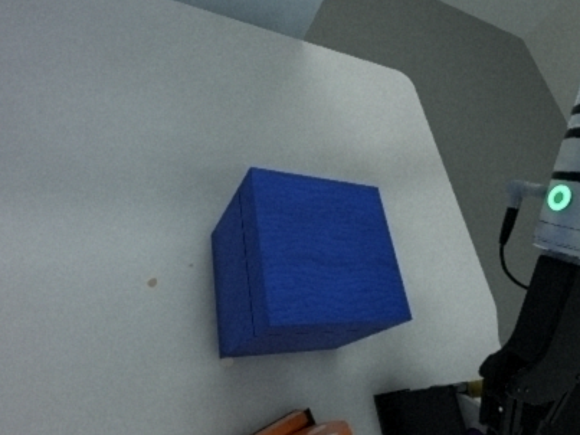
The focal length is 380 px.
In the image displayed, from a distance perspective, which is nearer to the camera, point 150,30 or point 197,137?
point 197,137

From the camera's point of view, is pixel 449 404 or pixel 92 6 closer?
pixel 449 404

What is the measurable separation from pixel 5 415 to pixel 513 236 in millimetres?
2186

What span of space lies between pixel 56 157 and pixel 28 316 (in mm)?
140

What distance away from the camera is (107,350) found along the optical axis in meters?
0.281

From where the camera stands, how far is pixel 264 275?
0.241 meters

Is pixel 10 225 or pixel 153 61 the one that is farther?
pixel 153 61

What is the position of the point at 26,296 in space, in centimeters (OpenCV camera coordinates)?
(-19.2, 6.0, 27.8)

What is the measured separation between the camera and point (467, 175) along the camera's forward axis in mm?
2043

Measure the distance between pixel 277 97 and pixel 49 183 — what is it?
0.927 ft

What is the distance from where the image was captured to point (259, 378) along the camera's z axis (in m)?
0.318

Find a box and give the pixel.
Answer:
(282,258)

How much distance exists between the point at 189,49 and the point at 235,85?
65mm

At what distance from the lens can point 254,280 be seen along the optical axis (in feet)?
0.838

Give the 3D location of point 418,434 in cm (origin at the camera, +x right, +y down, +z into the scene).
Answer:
(11.4, 19.5, 31.8)

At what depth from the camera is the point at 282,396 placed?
0.318 m

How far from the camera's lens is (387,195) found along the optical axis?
50.8 centimetres

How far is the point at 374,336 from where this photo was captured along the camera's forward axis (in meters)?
0.390
